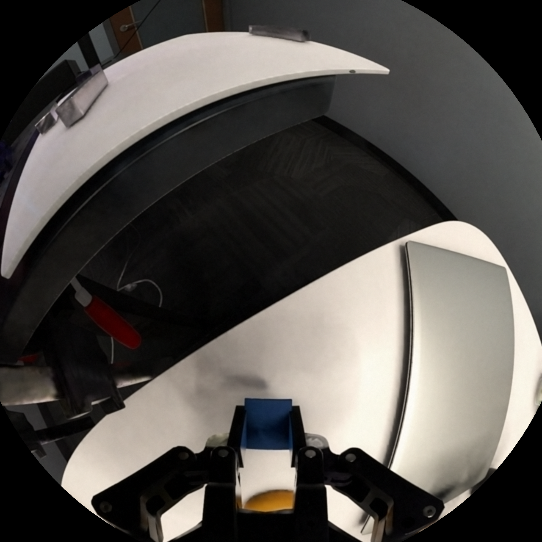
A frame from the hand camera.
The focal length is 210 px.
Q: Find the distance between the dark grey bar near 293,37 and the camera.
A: about 7.2 centimeters
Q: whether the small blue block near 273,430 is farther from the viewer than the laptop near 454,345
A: nope
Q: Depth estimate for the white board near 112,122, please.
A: about 3.9 centimeters
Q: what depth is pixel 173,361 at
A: about 21.0 centimeters
